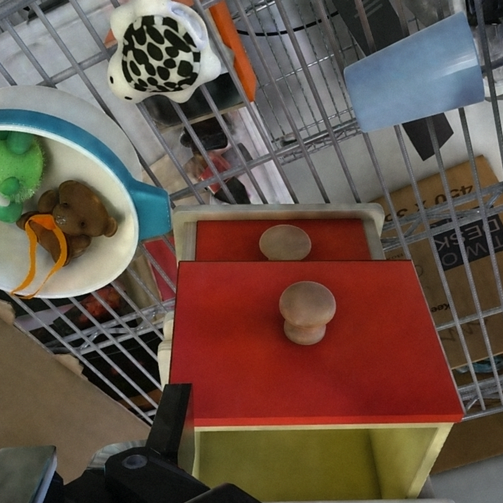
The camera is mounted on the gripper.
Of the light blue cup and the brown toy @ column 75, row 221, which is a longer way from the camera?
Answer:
the brown toy
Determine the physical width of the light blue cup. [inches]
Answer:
~1.7 in
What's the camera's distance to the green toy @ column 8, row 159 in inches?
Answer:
~13.8 in
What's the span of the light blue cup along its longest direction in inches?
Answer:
~2.7 in
